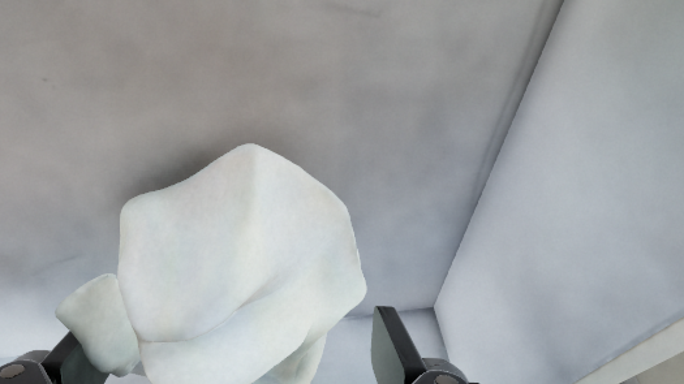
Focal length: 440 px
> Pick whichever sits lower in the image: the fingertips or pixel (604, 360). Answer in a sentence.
In the image, pixel (604, 360) appears lower than the fingertips.
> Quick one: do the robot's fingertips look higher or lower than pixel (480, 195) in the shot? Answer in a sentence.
In the shot, the robot's fingertips appear lower than pixel (480, 195).
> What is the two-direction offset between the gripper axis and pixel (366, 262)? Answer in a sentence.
The planar move that aligns the end effector with pixel (366, 262) is 51 mm to the right and 3 mm up.
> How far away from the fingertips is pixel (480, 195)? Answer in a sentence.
The Euclidean distance from the gripper fingertips to pixel (480, 195) is 98 mm.
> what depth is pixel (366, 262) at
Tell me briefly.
In camera coordinates, pixel (366, 262) has a depth of 204 mm.
